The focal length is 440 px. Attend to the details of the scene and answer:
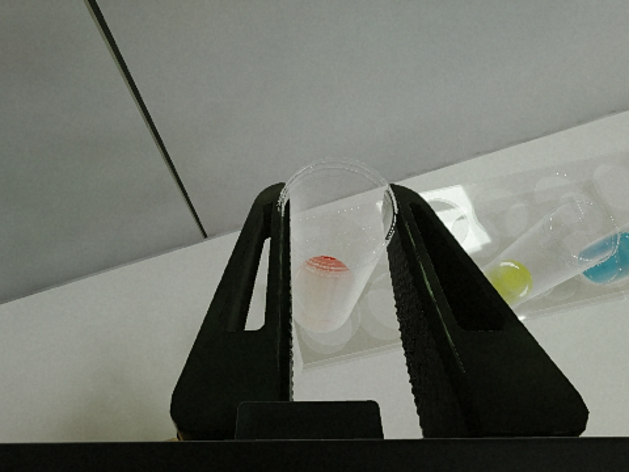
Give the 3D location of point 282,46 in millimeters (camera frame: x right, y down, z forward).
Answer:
(-14, -79, 183)

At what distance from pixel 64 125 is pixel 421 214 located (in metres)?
0.15

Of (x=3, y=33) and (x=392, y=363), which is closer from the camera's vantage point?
(x=3, y=33)

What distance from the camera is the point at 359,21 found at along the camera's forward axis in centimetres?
18.6

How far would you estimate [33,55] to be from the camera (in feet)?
0.47

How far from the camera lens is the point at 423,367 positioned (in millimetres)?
84

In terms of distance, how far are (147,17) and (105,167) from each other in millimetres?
88

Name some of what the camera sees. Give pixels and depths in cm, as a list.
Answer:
- test tube (326, 203): 13.8 cm

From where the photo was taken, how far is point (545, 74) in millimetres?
283

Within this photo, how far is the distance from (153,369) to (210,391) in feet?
0.80

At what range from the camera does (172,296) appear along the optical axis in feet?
0.99

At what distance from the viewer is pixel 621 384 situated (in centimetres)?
29.6

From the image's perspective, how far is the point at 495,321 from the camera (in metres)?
0.08

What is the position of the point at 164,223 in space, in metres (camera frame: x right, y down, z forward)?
(-0.100, -0.008, 0.284)

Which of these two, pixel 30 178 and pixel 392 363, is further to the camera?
pixel 392 363

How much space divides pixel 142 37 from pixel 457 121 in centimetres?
21.4

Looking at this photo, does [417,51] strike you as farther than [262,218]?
Yes

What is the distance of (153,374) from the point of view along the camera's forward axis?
0.28 metres
